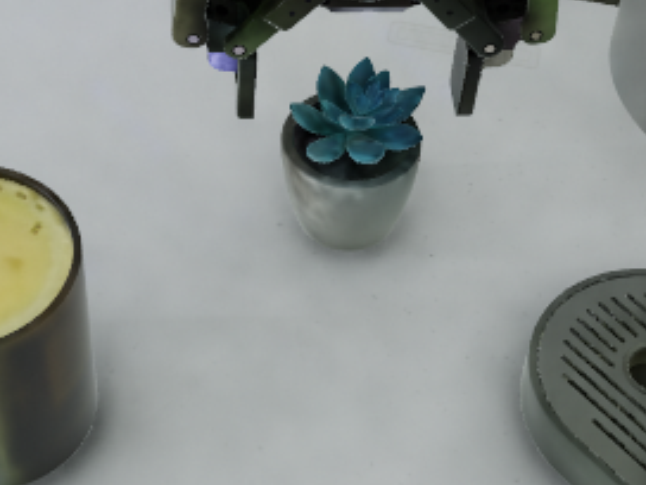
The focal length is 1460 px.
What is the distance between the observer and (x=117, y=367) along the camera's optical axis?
62.3 centimetres

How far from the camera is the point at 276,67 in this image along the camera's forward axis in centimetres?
74.4

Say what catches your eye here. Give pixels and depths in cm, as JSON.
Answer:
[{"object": "blue succulent", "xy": [328, 158], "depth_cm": 61.6}, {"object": "dark candle jar", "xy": [3, 274], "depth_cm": 53.1}]

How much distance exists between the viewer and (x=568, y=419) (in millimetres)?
580

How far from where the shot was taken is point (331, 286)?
65.6 centimetres

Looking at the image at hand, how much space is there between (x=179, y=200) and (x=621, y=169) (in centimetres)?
21.3

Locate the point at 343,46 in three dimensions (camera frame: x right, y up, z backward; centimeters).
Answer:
(1.0, 10.0, -75.6)

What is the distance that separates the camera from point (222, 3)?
0.584 metres

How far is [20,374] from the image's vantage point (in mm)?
522

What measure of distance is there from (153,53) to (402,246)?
0.173m

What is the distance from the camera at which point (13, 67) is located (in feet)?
2.415

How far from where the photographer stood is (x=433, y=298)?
25.74 inches

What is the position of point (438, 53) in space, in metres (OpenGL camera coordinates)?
(0.059, 0.097, -0.756)
